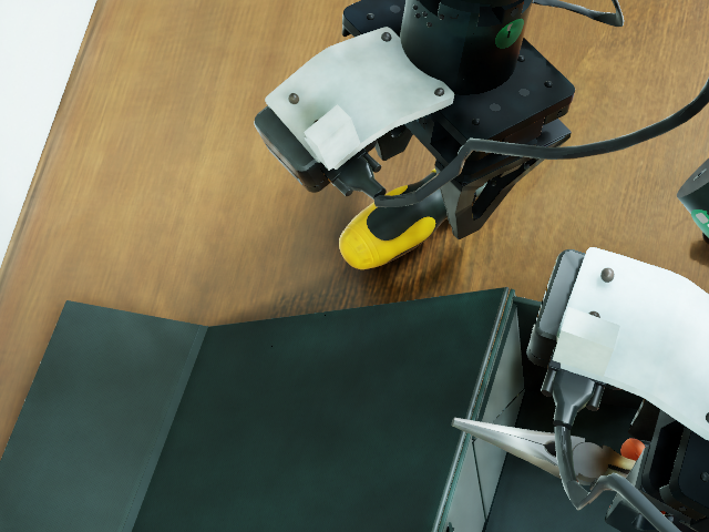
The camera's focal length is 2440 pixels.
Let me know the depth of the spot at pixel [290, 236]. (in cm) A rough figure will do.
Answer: 124
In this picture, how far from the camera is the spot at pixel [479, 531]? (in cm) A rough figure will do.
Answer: 112
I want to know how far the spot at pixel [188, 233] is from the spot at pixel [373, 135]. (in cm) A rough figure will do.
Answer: 18
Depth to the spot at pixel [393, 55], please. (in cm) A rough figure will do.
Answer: 113
